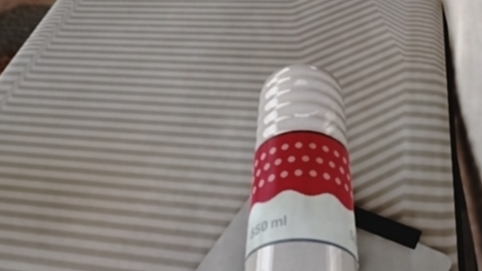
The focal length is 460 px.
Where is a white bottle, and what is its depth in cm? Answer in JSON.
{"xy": [311, 248], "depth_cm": 23.0}
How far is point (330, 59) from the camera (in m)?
0.415
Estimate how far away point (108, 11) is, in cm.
50.5
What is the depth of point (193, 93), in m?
0.408
